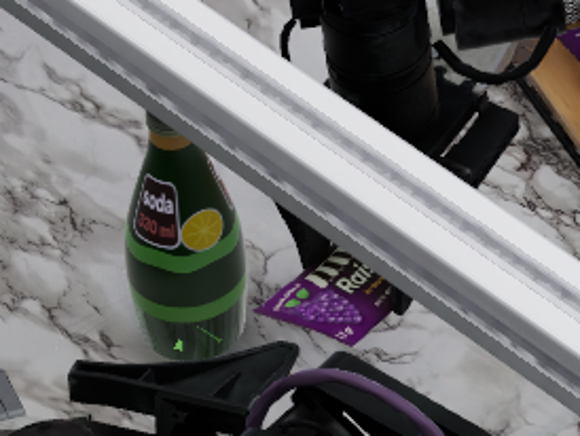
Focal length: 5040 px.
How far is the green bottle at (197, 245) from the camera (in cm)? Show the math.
Physical size ≈ 6.8 cm
Edges: (124, 245), (245, 245)
Apparent size = 245 − 124 = 121 px
Depth = focal length × physical size ÷ apparent size = 5040 × 6.8 ÷ 121 = 283.2 cm
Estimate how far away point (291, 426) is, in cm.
232.5
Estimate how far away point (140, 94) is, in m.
1.669
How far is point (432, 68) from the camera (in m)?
2.681
